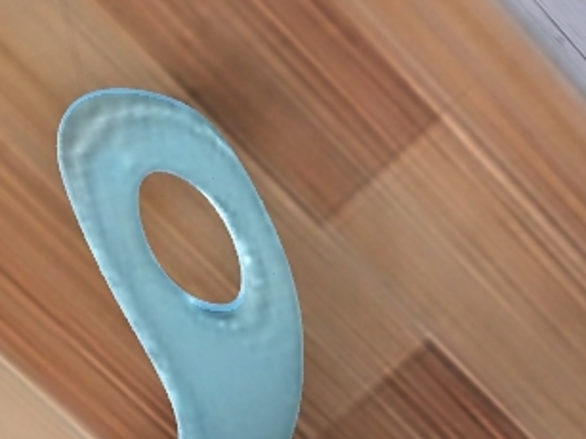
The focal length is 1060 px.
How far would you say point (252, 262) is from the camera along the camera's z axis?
0.160 meters

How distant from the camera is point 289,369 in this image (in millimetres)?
162

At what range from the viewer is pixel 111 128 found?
157mm

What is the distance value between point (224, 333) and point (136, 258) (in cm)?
1.8

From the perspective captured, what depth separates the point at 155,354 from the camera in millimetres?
159

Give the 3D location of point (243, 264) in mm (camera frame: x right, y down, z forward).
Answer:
(-8, 7, 161)

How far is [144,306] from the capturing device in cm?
15.9

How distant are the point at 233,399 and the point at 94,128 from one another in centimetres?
4.6

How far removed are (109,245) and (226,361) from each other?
25mm

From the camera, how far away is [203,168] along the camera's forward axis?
0.159 m

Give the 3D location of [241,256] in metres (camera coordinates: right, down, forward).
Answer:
(-0.008, 0.006, 0.161)

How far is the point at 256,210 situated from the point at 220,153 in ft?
0.034

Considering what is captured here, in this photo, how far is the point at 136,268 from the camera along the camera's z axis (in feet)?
0.519

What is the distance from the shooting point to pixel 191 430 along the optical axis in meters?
0.160

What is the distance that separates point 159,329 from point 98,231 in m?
0.017

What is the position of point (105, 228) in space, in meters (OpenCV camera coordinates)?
(-0.028, 0.001, 0.158)

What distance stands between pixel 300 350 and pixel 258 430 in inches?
0.54

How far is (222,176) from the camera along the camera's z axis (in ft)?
0.522
